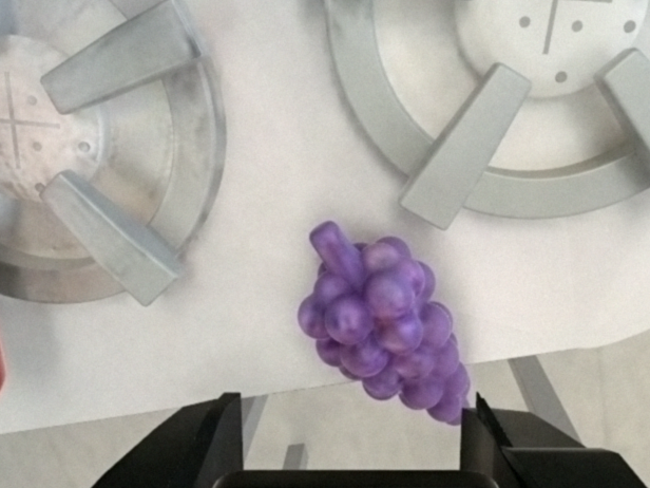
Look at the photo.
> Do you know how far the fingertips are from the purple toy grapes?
approx. 33 mm
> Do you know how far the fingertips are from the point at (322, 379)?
approx. 80 mm
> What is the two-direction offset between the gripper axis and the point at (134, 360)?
87 mm to the left, then 18 mm down
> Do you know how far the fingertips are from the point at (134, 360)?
approx. 119 mm
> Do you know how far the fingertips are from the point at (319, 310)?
approx. 40 mm
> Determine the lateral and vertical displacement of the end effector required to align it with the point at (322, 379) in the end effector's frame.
12 mm to the left, then 24 mm down
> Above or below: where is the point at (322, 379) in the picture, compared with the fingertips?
above
